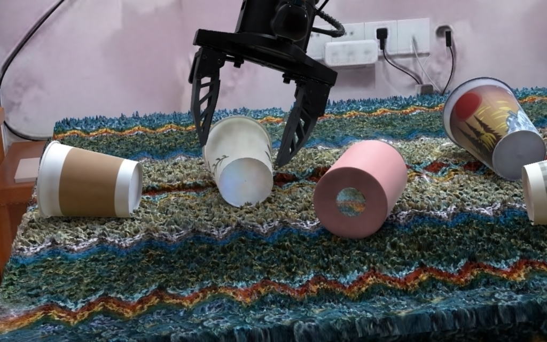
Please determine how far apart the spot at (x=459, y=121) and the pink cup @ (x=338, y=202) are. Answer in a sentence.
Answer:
The straight-line distance between the spot at (x=459, y=121) and the pink cup @ (x=338, y=202) is 0.254 metres.
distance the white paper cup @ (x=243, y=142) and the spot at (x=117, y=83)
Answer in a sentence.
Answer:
Taking depth into account, the white paper cup @ (x=243, y=142) and the spot at (x=117, y=83) are 1.655 metres apart.
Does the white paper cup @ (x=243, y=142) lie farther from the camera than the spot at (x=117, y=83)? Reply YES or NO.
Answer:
NO
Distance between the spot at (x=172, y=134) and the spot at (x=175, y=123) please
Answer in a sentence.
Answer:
The segment joining the spot at (x=172, y=134) and the spot at (x=175, y=123) has a length of 0.073 metres.
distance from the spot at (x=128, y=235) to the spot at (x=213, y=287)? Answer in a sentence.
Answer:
A string stretched from the spot at (x=128, y=235) to the spot at (x=213, y=287) would measure 0.160 metres.
